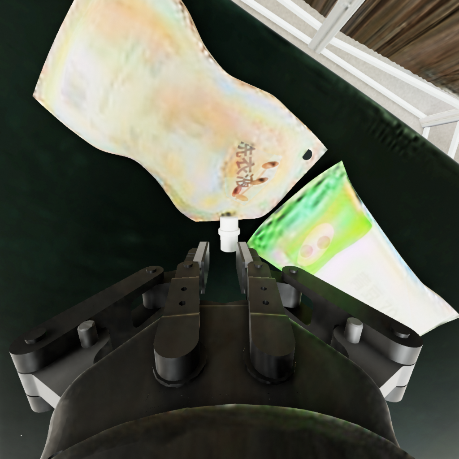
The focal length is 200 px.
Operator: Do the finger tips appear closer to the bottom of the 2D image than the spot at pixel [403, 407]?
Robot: No.
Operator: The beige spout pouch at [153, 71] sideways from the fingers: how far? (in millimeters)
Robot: Left by 41 mm.
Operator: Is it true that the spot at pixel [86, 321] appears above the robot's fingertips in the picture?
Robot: No.
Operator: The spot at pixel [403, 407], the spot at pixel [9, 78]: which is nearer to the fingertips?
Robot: The spot at pixel [9, 78].
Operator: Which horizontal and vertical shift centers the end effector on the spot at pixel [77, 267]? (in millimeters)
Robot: Left by 137 mm, down by 26 mm.
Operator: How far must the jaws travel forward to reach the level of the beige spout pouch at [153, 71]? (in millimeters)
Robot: 11 mm.
